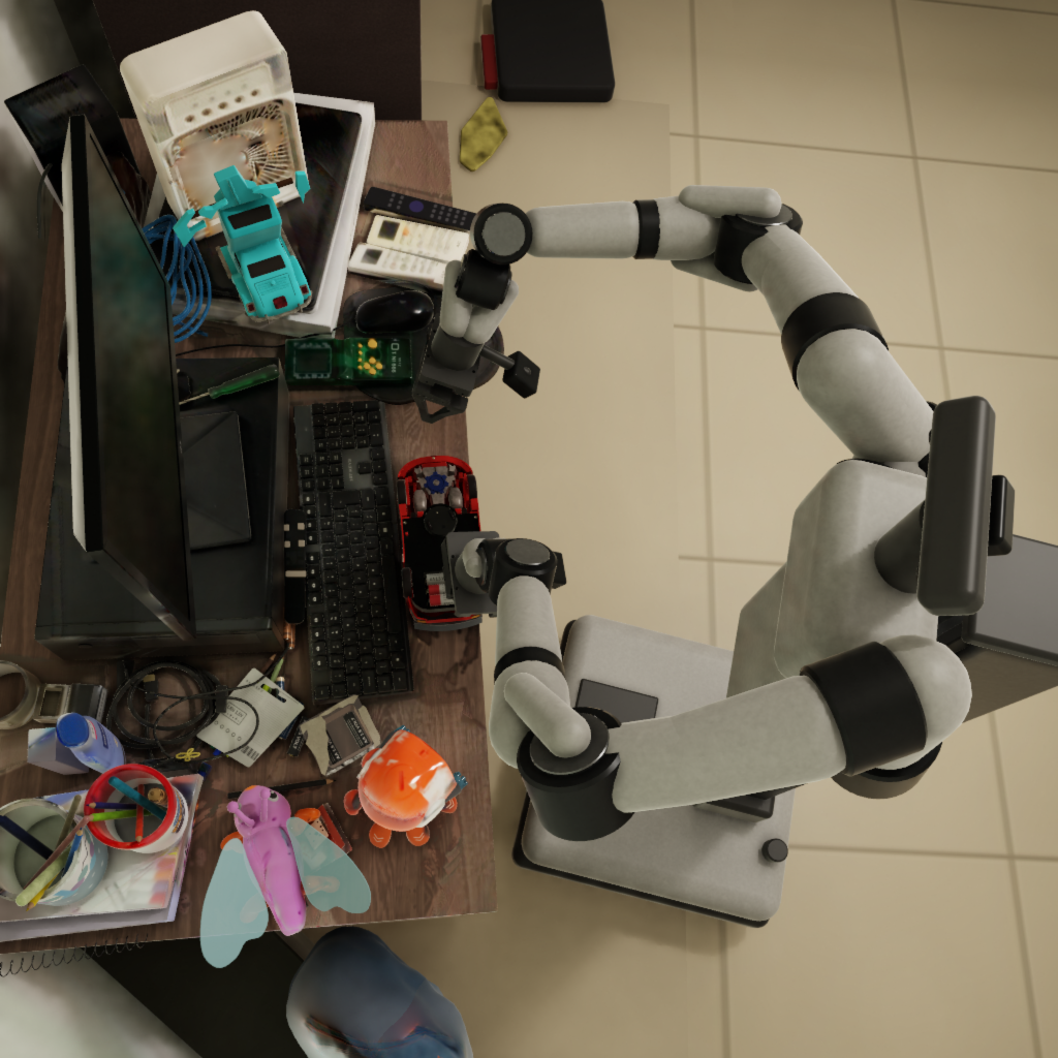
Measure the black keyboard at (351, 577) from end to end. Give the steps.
Physical size ~ 42.1 cm
Edge pixels: (334, 402), (363, 698)
Size in the image = sqrt((363 - 334)**2 + (698 - 402)**2) = 297 px
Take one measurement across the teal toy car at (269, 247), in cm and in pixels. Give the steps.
Physical size ~ 18.9 cm
Edge pixels: (218, 190), (312, 294)
Size in the image = sqrt((312 - 218)**2 + (294 - 190)**2) = 140 px
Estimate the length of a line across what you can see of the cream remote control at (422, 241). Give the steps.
Physical size ~ 14.9 cm
Edge pixels: (369, 231), (465, 250)
Size in the image = sqrt((465 - 369)**2 + (250 - 231)**2) = 98 px
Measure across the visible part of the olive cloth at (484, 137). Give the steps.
Physical size ~ 11.0 cm
Edge pixels: (466, 122), (497, 148)
Size in the image = sqrt((497 - 466)**2 + (148 - 122)**2) = 40 px
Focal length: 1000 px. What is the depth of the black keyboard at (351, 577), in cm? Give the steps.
Distance from the camera = focal length * physical size / size in the image = 1000 * 42.1 / 297 = 141.8 cm
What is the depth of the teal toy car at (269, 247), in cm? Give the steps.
Distance from the camera = focal length * physical size / size in the image = 1000 * 18.9 / 140 = 135.0 cm
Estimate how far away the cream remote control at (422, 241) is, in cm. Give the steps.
Distance from the camera = focal length * physical size / size in the image = 1000 * 14.9 / 98 = 152.0 cm
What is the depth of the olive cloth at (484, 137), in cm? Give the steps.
Distance from the camera = focal length * physical size / size in the image = 1000 * 11.0 / 40 = 275.0 cm
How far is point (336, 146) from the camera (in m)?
1.52
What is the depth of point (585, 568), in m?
2.16
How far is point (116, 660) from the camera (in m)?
1.27
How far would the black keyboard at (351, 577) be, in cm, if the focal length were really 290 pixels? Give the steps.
Distance from the camera = focal length * physical size / size in the image = 290 * 42.1 / 297 = 41.1 cm
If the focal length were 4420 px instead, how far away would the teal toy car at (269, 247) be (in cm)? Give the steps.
Distance from the camera = focal length * physical size / size in the image = 4420 * 18.9 / 140 = 596.7 cm
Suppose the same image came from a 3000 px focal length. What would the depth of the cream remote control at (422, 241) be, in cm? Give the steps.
Distance from the camera = focal length * physical size / size in the image = 3000 * 14.9 / 98 = 456.1 cm
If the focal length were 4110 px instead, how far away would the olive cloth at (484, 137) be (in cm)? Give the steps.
Distance from the camera = focal length * physical size / size in the image = 4110 * 11.0 / 40 = 1130.2 cm
